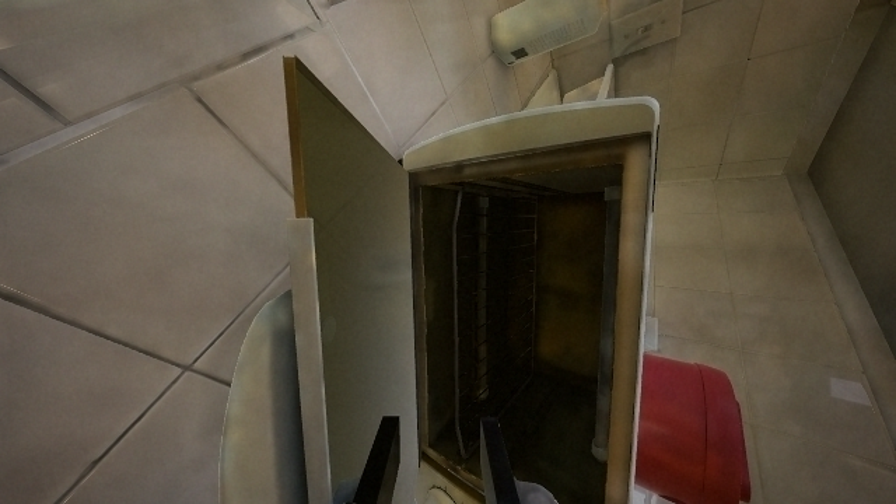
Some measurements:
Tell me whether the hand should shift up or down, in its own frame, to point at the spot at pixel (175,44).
up
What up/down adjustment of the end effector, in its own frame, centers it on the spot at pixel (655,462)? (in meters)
down 0.096 m
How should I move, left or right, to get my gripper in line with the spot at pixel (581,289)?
right
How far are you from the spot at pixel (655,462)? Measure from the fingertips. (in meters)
0.213 m
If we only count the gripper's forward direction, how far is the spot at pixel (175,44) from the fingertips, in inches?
1.5 in
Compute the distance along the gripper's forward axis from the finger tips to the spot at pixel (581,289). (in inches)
9.1 in
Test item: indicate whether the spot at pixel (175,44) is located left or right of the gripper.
left
